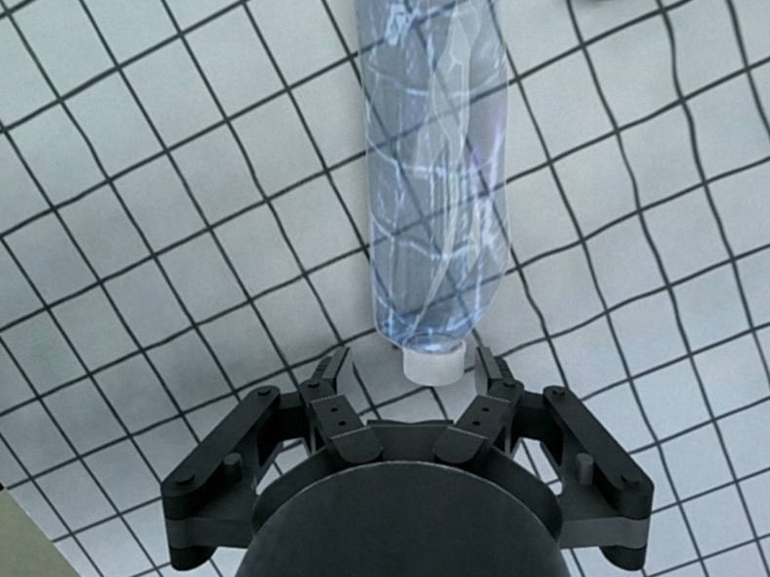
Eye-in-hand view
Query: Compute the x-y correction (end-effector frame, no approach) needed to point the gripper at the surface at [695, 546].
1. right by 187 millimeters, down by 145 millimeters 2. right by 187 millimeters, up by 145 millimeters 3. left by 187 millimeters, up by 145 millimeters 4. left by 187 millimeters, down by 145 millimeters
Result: 1
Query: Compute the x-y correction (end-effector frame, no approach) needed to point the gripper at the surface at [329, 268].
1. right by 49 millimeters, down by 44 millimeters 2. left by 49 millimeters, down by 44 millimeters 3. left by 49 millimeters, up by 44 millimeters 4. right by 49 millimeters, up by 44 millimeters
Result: 3
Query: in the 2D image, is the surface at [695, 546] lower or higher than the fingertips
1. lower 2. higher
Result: 1
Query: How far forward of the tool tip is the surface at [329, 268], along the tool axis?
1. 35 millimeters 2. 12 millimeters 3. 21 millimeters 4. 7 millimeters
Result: 1
